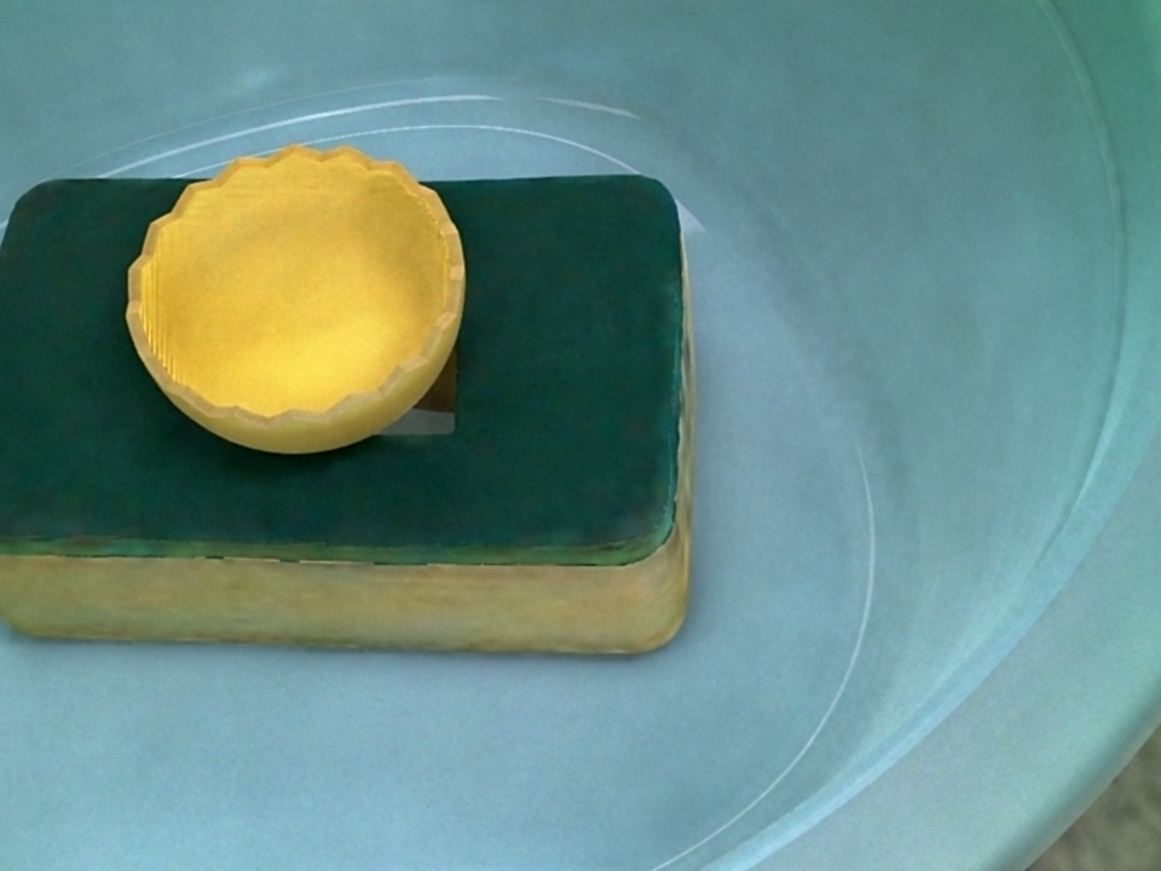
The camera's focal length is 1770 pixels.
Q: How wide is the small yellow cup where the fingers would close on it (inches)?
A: 1.9 inches
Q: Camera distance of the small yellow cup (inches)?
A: 10.5 inches
